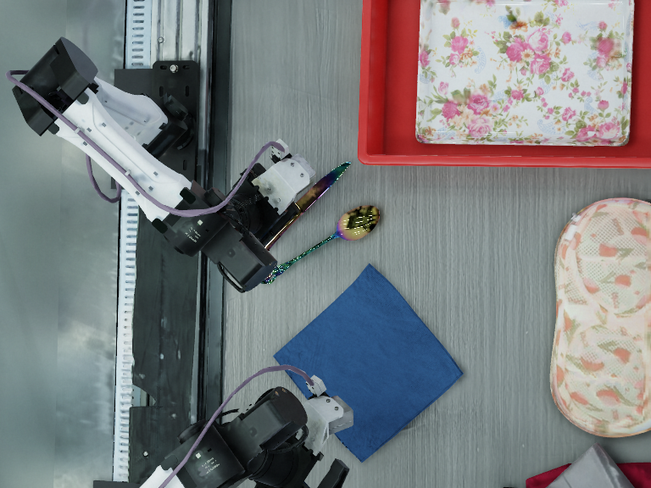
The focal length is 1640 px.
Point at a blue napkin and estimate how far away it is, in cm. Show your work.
Pixel: (380, 369)
Edges: (322, 312), (414, 418)
Size in the image = sqrt((414 - 322)^2 + (418 - 312)^2) = 140 px
True size ≈ 20.1 cm
Depth = focal length * true size / size in the image = 1640 * 20.1 / 140 = 235.5 cm
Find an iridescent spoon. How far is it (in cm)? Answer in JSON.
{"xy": [358, 222], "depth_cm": 233.3}
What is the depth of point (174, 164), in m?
2.400
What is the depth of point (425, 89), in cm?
230.2
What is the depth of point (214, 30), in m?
2.428
